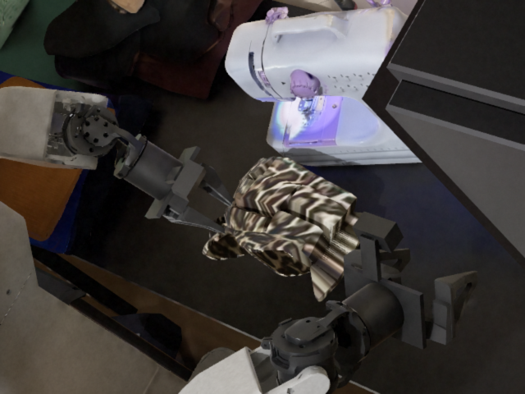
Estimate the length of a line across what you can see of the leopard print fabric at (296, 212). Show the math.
Real span ≈ 13.4 cm
Endpoints: (268, 267), (316, 174)
Apparent span = sqrt((316 - 268)^2 + (267 - 174)^2) = 105 px
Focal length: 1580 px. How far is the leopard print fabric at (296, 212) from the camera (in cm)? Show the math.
Depth = focal length * real span / apparent span = 1580 * 13.4 / 105 = 201.6 cm
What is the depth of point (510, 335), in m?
1.858
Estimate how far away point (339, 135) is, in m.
2.039
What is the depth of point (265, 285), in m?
2.085
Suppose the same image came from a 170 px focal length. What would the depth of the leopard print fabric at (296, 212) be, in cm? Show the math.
Depth = focal length * real span / apparent span = 170 * 13.4 / 105 = 21.7 cm
